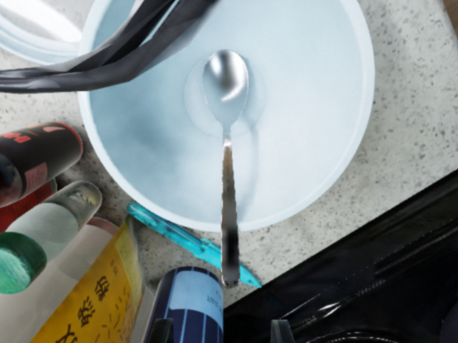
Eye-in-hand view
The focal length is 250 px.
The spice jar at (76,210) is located 17.5 cm from the end effector's fingertips.
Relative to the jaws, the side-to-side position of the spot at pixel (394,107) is 16.3 cm right.
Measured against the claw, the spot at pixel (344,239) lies right.
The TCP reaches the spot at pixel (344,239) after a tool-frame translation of 14.3 cm right, 3.0 cm down and 18.1 cm forward.
